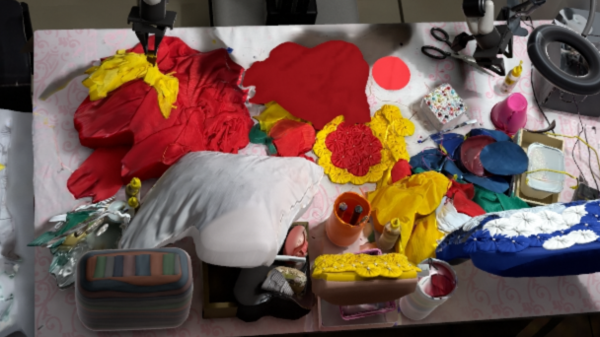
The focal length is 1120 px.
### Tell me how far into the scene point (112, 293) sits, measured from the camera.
About 2.26 m from the camera.

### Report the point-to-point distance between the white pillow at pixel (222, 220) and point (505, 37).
Looks like 0.88 m.

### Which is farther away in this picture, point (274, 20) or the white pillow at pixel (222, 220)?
Point (274, 20) is more distant.

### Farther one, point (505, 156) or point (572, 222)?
Point (505, 156) lies farther out.

